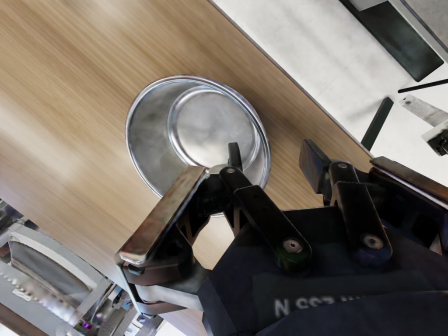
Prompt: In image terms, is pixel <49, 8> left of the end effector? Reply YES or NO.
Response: YES

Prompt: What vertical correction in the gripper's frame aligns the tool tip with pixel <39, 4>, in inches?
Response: up: 4in

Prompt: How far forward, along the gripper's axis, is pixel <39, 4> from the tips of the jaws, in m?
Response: 0.11m

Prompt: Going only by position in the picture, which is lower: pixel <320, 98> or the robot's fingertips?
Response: the robot's fingertips

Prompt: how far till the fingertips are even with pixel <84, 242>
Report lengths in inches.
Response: 5in

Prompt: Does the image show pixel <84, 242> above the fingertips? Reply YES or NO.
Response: NO

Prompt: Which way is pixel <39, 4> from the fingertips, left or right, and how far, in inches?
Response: left: 8in

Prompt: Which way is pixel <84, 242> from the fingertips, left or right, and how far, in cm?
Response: left: 26cm

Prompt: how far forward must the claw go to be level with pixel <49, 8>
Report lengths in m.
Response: 0.10m

